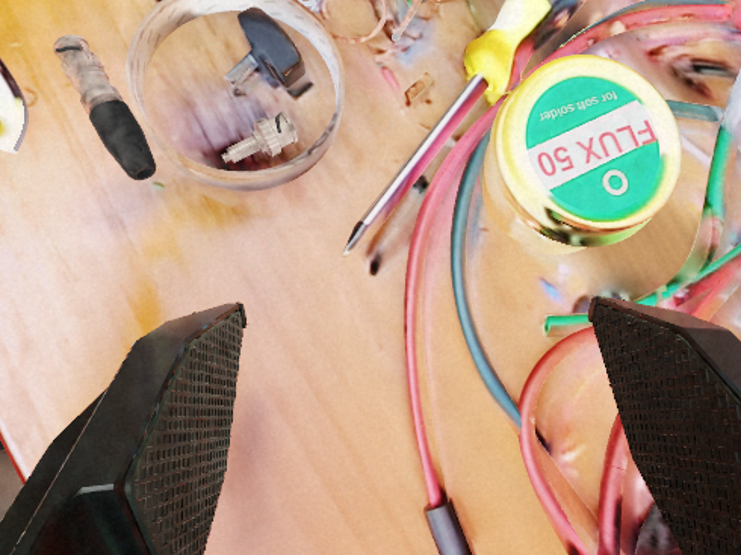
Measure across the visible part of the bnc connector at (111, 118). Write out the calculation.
Actual size ~ 6.1 cm
Edge pixels: (62, 36), (147, 178)
Apparent size = sqrt((147 - 62)**2 + (178 - 36)**2) = 165 px
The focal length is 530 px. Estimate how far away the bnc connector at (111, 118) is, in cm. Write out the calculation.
Distance from the camera = focal length * actual size / apparent size = 530 * 6.1 / 165 = 19.6 cm
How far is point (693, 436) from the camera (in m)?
0.073
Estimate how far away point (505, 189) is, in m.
0.201
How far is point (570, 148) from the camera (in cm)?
19.9
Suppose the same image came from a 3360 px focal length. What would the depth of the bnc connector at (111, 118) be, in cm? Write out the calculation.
Distance from the camera = focal length * actual size / apparent size = 3360 * 6.1 / 165 = 124.2 cm
